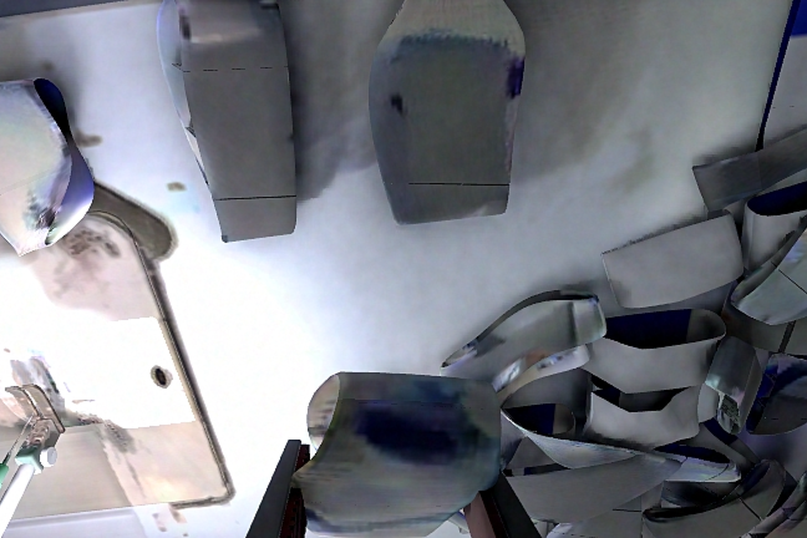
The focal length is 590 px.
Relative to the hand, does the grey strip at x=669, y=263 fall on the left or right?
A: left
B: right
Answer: B
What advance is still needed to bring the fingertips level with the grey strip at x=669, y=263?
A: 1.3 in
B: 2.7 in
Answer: B
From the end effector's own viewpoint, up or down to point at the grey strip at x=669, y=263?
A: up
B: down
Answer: A
